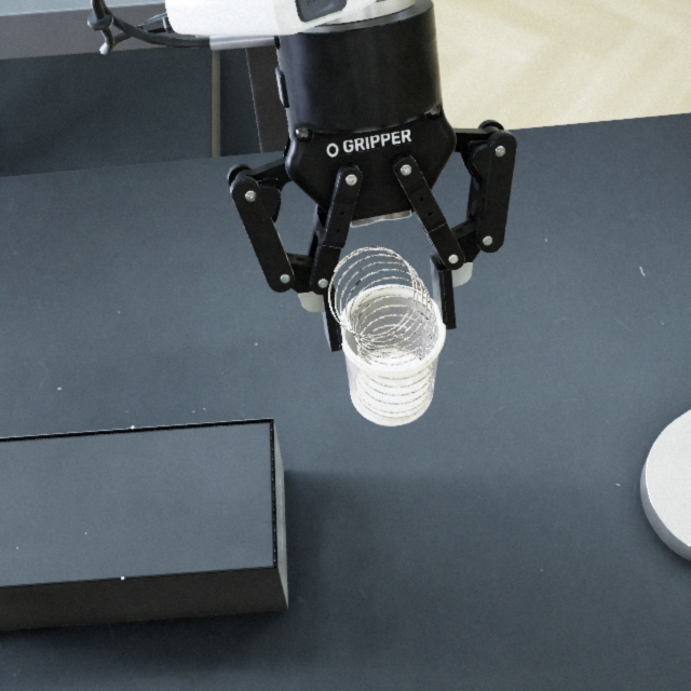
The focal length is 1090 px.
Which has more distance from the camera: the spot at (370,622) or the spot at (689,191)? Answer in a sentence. In this photo, of the spot at (689,191) and the spot at (370,622), the more distant one is the spot at (689,191).
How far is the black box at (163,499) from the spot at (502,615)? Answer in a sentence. The straight-line distance between the black box at (163,499) and the spot at (502,615) is 9 in.
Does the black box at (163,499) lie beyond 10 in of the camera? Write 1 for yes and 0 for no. 1
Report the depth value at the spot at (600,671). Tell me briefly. The depth of the spot at (600,671) is 26 in.
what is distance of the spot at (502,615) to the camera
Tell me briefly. The spot at (502,615) sits 27 in from the camera.
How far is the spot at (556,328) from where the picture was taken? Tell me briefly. The spot at (556,328) is at a depth of 31 in.
